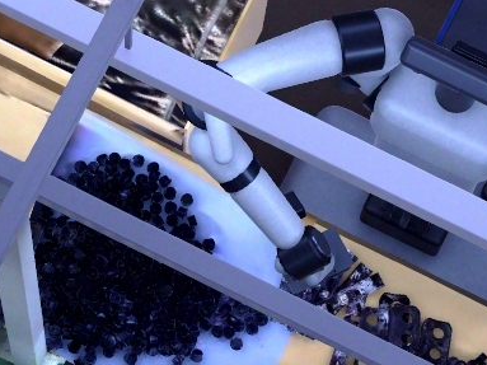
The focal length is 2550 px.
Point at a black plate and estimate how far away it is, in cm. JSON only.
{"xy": [397, 314], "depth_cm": 409.5}
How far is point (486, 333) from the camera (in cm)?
410.4
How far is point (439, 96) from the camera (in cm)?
362.7
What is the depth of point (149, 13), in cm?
422.2
